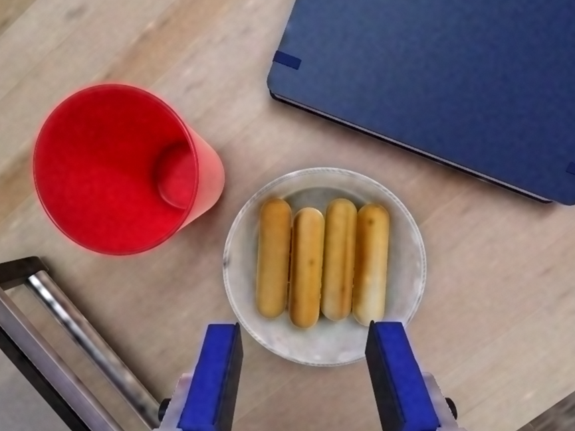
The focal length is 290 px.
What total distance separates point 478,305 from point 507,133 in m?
0.12

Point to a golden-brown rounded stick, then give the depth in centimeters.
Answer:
(330, 298), 17.2 centimeters

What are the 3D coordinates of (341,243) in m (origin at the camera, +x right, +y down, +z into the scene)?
(0.031, 0.016, 0.167)

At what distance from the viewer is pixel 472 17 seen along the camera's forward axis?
0.562ft

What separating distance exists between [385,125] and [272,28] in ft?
0.34

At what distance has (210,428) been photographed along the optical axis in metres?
0.08

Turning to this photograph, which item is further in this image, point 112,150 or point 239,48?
point 239,48

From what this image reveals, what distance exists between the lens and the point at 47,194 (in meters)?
0.14

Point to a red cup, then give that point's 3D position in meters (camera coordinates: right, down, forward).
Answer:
(157, 173), at (-0.094, -0.031, 0.214)

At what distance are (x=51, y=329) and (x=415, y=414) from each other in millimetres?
269

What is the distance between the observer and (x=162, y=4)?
20.4cm

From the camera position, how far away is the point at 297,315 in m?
0.17

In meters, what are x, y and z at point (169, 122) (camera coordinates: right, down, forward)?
(-0.068, -0.054, 0.169)

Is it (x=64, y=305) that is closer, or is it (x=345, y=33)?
(x=345, y=33)

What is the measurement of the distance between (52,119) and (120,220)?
0.06 meters

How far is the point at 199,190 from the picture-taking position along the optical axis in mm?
138

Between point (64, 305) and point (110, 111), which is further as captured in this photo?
point (64, 305)

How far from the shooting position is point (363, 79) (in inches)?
7.08

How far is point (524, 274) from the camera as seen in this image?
205mm
